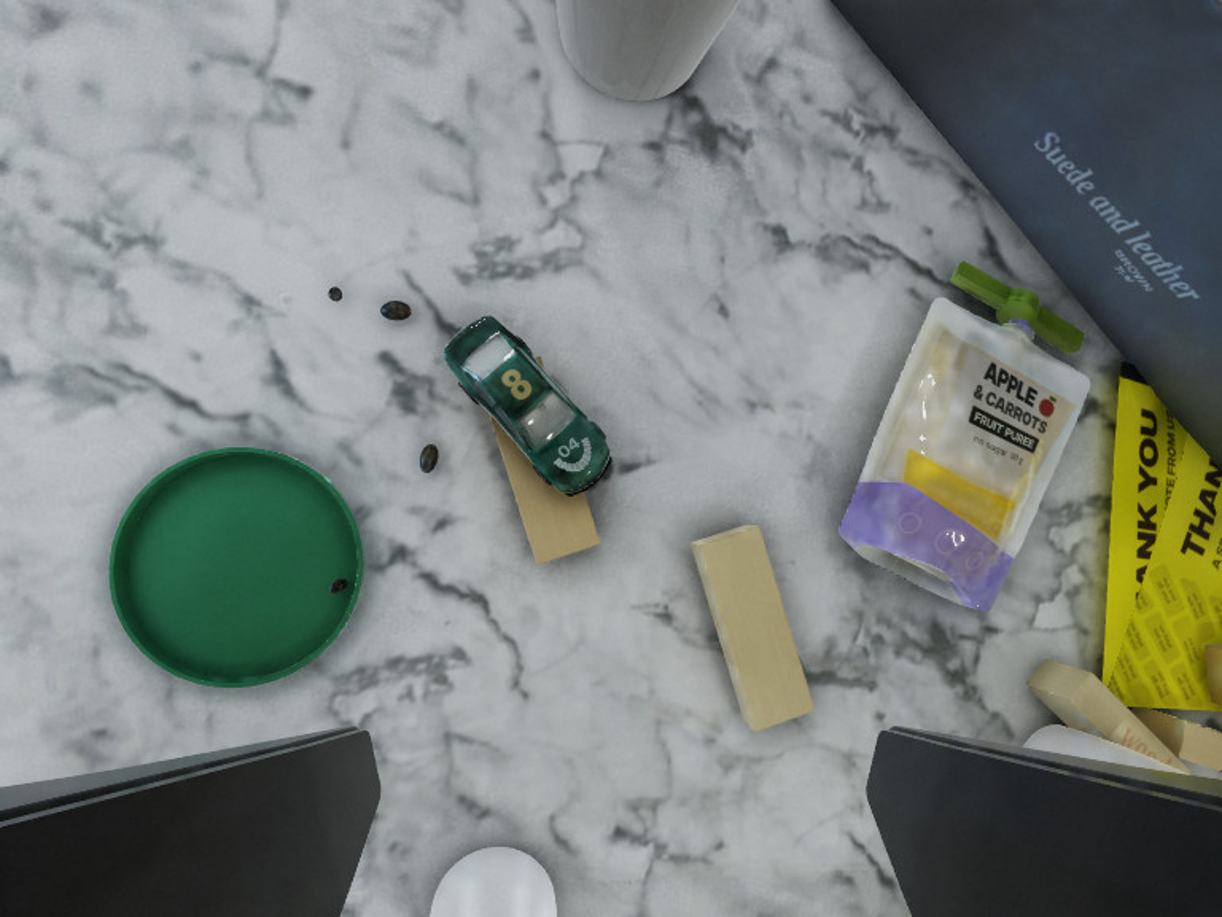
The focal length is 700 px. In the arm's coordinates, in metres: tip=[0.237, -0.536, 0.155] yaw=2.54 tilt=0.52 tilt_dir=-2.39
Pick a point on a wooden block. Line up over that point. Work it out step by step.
Wooden block: pixel (737, 553)
Where the gripper would land: (554, 579)
Offset right in the picture ≈ 0.070 m
Offset up in the picture ≈ 0.011 m
Picture right, in the arm's axes = (cos(yaw), sin(yaw)) = (cos(2.54), sin(2.54)) = (-0.824, 0.566)
Picture up, in the arm's axes = (-sin(yaw), cos(yaw)) = (-0.566, -0.824)
Move = offset right × picture right + offset up × picture up = 0.070 × (-0.824, 0.566) + 0.011 × (-0.566, -0.824) = (-0.064, 0.031) m
Target = tip + move = (0.237, -0.536) + (-0.064, 0.031) = (0.173, -0.505) m
Distance to move = √((-0.064)² + 0.031²) = 0.071 m
Lined up before the move (within 0.02 m)? 0.071 ≥ 0.02, so no
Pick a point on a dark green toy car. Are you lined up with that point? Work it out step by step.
Dark green toy car: pixel (552, 427)
Where the gripper would land: (554, 579)
Offset right in the picture ≈ -0.003 m
Offset up in the picture ≈ 0.057 m
Picture right, in the arm's axes = (cos(yaw), sin(yaw)) = (cos(2.54), sin(2.54)) = (-0.824, 0.566)
Picture up, in the arm's axes = (-sin(yaw), cos(yaw)) = (-0.566, -0.824)
Move = offset right × picture right + offset up × picture up = -0.003 × (-0.824, 0.566) + 0.057 × (-0.566, -0.824) = (-0.030, -0.049) m
Target = tip + move = (0.237, -0.536) + (-0.030, -0.049) = (0.207, -0.585) m
Distance to move = √((-0.030)² + (-0.049)²) = 0.057 m
Lined up (within 0.02 m)? 0.057 ≥ 0.02, so no
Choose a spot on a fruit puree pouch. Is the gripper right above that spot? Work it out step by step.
Fruit puree pouch: pixel (974, 386)
Where the gripper would land: (554, 579)
Offset right in the picture ≈ 0.163 m
Offset up in the picture ≈ 0.077 m
Picture right, in the arm's axes = (cos(yaw), sin(yaw)) = (cos(2.54), sin(2.54)) = (-0.824, 0.566)
Picture up, in the arm's axes = (-sin(yaw), cos(yaw)) = (-0.566, -0.824)
Move = offset right × picture right + offset up × picture up = 0.163 × (-0.824, 0.566) + 0.077 × (-0.566, -0.824) = (-0.178, 0.029) m
Target = tip + move = (0.237, -0.536) + (-0.178, 0.029) = (0.059, -0.507) m
Distance to move = √((-0.178)² + 0.029²) = 0.180 m
Lined up (within 0.02 m)? 0.180 ≥ 0.02, so no
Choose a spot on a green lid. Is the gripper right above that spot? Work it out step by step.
Green lid: pixel (201, 602)
Where the gripper would land: (554, 579)
Offset right in the picture ≈ -0.129 m
Offset up in the picture ≈ -0.006 m
Picture right, in the arm's axes = (cos(yaw), sin(yaw)) = (cos(2.54), sin(2.54)) = (-0.824, 0.566)
Picture up, in the arm's axes = (-sin(yaw), cos(yaw)) = (-0.566, -0.824)
Move = offset right × picture right + offset up × picture up = -0.129 × (-0.824, 0.566) + (-0.006) × (-0.566, -0.824) = (0.110, -0.068) m
Target = tip + move = (0.237, -0.536) + (0.110, -0.068) = (0.347, -0.604) m
Distance to move = √(0.110² + (-0.068)²) = 0.129 m
Lined up (within 0.02 m)? 0.129 ≥ 0.02, so no
